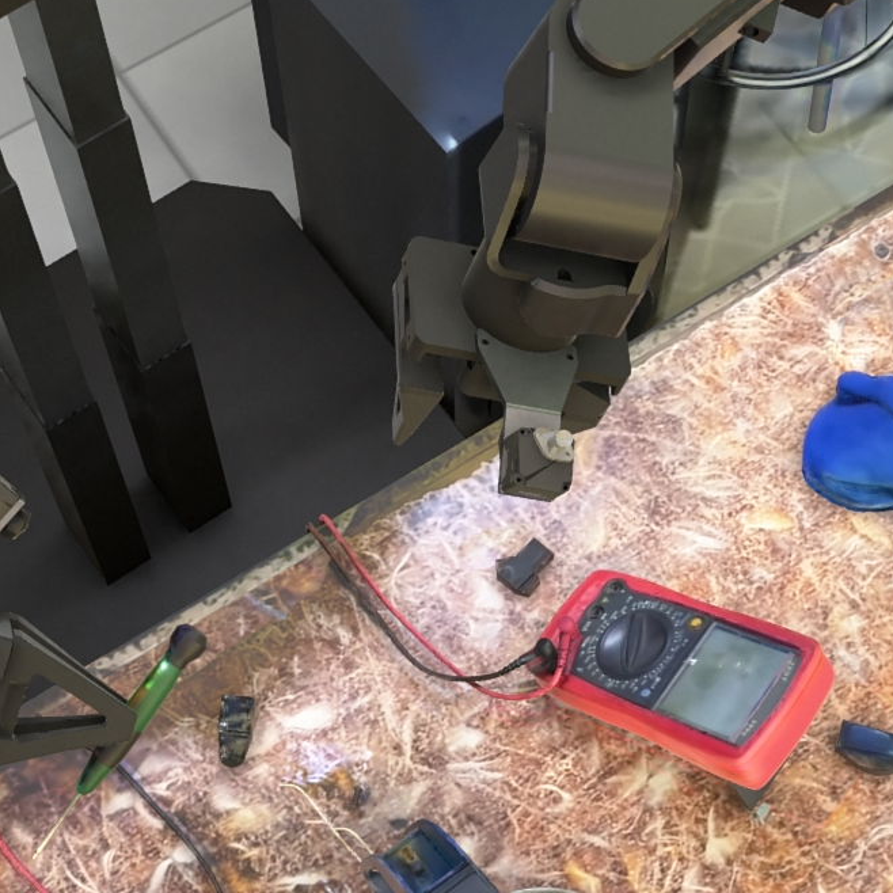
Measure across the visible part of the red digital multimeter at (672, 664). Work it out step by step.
Physical size ~ 8.5 cm
Opposite edges: (635, 734), (707, 602)
Size in pixels = sqrt((707 - 635)**2 + (734 - 602)**2) = 150 px
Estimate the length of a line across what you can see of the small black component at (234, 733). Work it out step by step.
Physical size ~ 4.2 cm
Opposite edges: (230, 767), (239, 696)
Size in pixels = sqrt((239 - 230)**2 + (767 - 696)**2) = 72 px
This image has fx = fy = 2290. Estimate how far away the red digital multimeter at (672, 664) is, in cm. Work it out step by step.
Depth = focal length * physical size / size in pixels = 2290 * 8.5 / 150 = 129.8 cm
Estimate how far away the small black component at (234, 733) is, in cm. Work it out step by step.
Depth = focal length * physical size / size in pixels = 2290 * 4.2 / 72 = 133.6 cm
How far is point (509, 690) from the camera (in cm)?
135.6
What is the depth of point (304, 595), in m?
1.388
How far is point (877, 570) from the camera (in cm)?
138.0
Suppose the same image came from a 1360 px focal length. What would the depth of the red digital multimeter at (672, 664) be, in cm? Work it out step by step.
Depth = focal length * physical size / size in pixels = 1360 * 8.5 / 150 = 77.1 cm
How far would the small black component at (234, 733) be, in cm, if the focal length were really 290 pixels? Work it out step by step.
Depth = focal length * physical size / size in pixels = 290 * 4.2 / 72 = 16.9 cm
